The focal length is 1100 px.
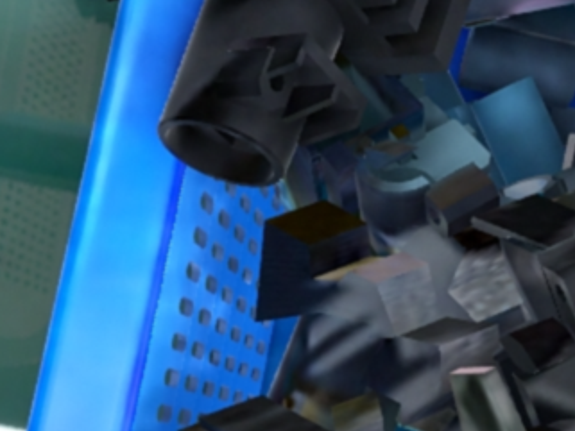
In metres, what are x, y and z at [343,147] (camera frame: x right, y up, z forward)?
(0.011, 0.013, 0.220)

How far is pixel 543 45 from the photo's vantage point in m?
0.290

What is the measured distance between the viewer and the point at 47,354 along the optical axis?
0.214 metres

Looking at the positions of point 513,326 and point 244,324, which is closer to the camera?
point 513,326

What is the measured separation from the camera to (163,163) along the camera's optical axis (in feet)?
0.722

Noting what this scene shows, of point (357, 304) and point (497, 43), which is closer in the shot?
point (357, 304)

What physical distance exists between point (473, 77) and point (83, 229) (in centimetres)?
12.2

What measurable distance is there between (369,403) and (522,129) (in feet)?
0.334

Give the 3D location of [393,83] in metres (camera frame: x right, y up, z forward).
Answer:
(0.022, 0.028, 0.234)

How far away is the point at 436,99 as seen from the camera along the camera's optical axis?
0.962 feet

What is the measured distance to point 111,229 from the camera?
0.217 m

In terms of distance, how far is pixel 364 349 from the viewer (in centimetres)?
21.7

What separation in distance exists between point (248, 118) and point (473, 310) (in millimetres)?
62

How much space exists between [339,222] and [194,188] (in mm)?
32

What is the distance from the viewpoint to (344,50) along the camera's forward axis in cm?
22.8

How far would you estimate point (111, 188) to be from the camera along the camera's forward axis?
0.219 m
